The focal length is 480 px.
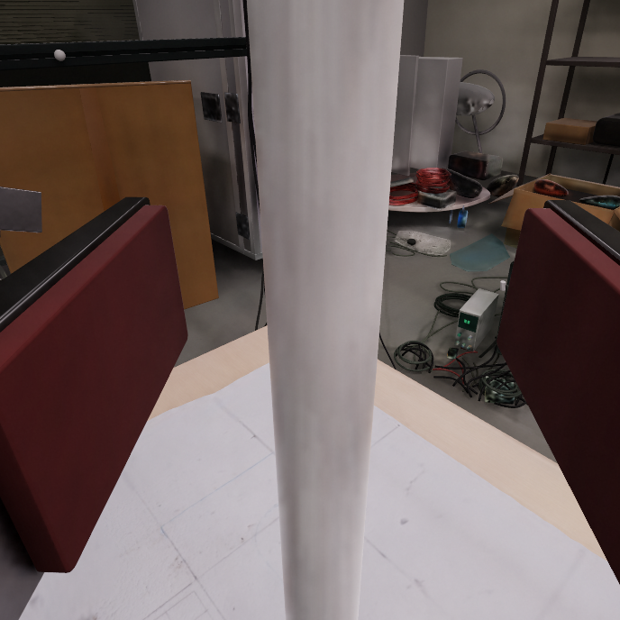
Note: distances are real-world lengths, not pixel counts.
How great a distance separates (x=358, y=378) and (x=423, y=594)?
0.37 meters

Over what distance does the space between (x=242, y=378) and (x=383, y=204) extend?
0.56 metres

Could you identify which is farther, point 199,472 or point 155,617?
point 199,472

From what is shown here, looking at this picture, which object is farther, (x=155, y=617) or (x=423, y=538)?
(x=423, y=538)

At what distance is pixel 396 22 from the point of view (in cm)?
5.4

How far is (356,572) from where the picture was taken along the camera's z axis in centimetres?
10.5

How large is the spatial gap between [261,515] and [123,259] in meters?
0.42

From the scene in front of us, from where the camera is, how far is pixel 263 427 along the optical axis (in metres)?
0.53

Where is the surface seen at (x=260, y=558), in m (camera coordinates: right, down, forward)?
(-0.041, 0.206, 0.396)

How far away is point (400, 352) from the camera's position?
173.3 centimetres

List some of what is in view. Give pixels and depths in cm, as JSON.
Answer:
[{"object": "white hook stand", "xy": [336, 143], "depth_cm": 5.7}]

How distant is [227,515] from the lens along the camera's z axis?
0.43 metres

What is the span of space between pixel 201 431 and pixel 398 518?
0.23m

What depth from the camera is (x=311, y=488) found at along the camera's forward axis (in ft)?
0.28

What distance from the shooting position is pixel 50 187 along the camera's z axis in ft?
5.67

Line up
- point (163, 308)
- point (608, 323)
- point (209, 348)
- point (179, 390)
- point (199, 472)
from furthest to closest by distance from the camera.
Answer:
point (209, 348) > point (179, 390) > point (199, 472) > point (163, 308) > point (608, 323)

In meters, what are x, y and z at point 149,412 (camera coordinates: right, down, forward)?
(-0.021, 0.014, 0.064)

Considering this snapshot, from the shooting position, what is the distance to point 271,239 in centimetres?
6.6
